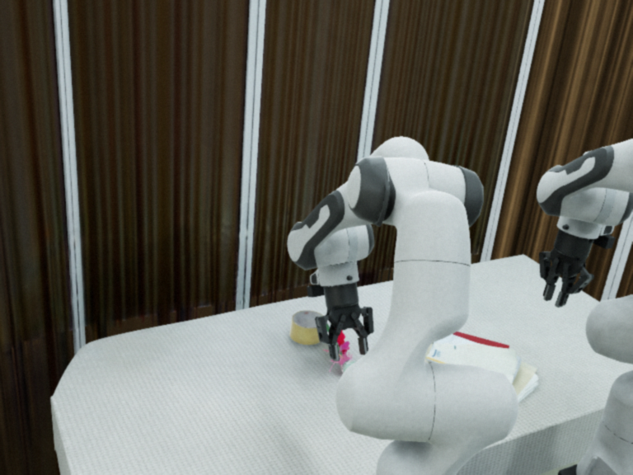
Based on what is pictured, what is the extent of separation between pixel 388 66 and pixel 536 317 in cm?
81.5

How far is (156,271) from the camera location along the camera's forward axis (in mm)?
1867

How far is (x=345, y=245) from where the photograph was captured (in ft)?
4.757

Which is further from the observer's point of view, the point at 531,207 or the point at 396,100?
the point at 531,207

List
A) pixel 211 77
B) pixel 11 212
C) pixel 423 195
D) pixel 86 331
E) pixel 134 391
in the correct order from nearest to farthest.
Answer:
pixel 423 195
pixel 134 391
pixel 11 212
pixel 211 77
pixel 86 331

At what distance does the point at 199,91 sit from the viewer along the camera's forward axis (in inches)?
67.00

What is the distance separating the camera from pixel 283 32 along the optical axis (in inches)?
68.71

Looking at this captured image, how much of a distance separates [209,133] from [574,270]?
914 millimetres

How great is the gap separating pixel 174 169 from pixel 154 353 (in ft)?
1.504

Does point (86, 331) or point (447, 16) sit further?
point (447, 16)

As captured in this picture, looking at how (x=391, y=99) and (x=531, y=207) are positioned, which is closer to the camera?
(x=391, y=99)

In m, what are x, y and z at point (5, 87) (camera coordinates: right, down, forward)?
(-0.653, -0.316, 1.483)

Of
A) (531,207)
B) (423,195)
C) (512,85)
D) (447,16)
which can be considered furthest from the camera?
(531,207)

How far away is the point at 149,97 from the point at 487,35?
1037 millimetres

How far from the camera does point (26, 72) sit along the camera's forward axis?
151.0 cm

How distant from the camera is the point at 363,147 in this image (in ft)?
6.880

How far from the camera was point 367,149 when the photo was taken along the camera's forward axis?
6.898ft

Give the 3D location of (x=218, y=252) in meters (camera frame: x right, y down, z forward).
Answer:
(-0.263, 0.041, 1.904)

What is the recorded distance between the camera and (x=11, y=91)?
1.500 meters

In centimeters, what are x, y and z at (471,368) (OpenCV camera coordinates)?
(21.8, 18.3, 99.2)

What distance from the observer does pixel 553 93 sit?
2.222 m

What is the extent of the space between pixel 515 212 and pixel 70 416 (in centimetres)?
159.0

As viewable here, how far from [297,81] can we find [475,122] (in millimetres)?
670
